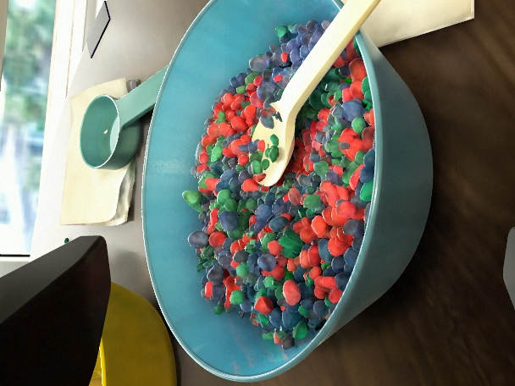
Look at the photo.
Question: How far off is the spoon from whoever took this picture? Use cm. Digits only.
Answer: 21.8

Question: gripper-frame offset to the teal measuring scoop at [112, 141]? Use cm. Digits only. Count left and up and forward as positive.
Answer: [12.7, -11.4, 41.0]

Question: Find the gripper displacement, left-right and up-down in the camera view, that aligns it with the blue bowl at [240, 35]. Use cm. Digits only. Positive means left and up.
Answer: [1.5, 0.3]

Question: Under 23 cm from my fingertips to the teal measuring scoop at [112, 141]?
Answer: nope

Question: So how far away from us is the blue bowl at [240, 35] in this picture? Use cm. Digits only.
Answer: 31.4

